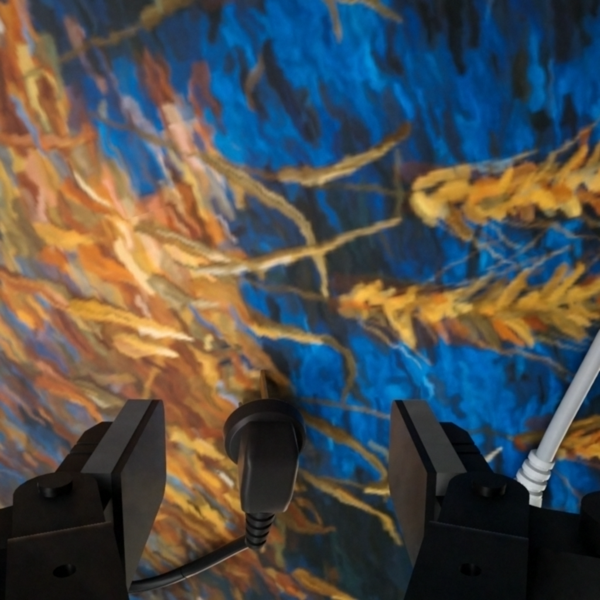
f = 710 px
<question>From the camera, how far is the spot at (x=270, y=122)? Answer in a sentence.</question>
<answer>Relative to the camera, the spot at (x=270, y=122) sits at a depth of 25.7 centimetres.</answer>
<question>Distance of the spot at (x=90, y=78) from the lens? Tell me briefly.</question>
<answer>The spot at (x=90, y=78) is at a depth of 25.0 centimetres.</answer>
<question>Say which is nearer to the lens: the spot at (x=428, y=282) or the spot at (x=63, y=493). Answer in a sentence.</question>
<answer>Of the spot at (x=428, y=282) and the spot at (x=63, y=493), the camera is closer to the spot at (x=63, y=493).</answer>
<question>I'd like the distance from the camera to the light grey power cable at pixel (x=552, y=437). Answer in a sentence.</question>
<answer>The distance from the camera to the light grey power cable at pixel (x=552, y=437) is 29.5 centimetres.</answer>
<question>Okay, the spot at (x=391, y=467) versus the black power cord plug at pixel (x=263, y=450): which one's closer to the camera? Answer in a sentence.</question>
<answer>Of the black power cord plug at pixel (x=263, y=450) and the spot at (x=391, y=467), the one nearer the lens is the spot at (x=391, y=467).</answer>
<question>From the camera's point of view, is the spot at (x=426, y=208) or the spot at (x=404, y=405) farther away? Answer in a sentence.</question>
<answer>Measured from the camera, the farther of the spot at (x=404, y=405) and the spot at (x=426, y=208) is the spot at (x=426, y=208).</answer>
